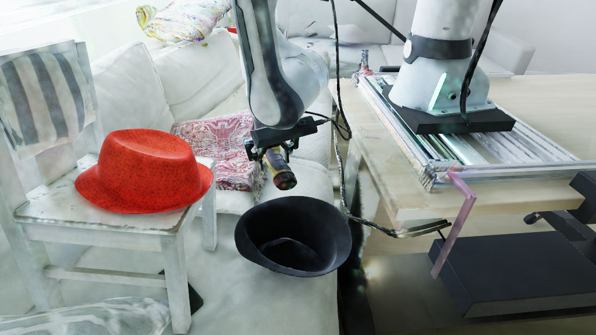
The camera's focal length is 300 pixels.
Prompt: Does the striped chair backrest at (30, 100) sit beyond the 40in mark from the camera?
(a) Yes
(b) No
Response: (b)

Prompt: How far is the red hat at (140, 180) from me, looking through this camera?
(a) 9.1in
(b) 20.5in
(c) 13.7in
(d) 30.6in
Response: (b)

Prompt: Which is nearer to the camera, would you say: the spot at pixel (244, 244) or the spot at pixel (547, 291)?
(a) the spot at pixel (244, 244)
(b) the spot at pixel (547, 291)
Response: (a)

Prompt: is the black hat at (283, 226) further away than 40in from cam
(a) Yes
(b) No
Response: (b)

Prompt: how far between the spot at pixel (541, 280) and the black hat at (283, 226)
(a) 32.8in
(b) 70.9in
Response: (a)

Prompt: I need the actual distance from the red hat at (140, 180) to the striped chair backrest at (30, 100), not the on-screen one.
(a) 8.1in
(b) 21.1in
(c) 13.1in
Response: (a)

Prompt: At what distance from the camera does the spot at pixel (129, 234) appear?
(a) 12.2in
(b) 32.8in
(c) 20.0in
Response: (c)

Prompt: Please tell me the depth of the spot at pixel (541, 280) as seen from the camera.
(a) 36.4in
(b) 25.1in
Response: (a)

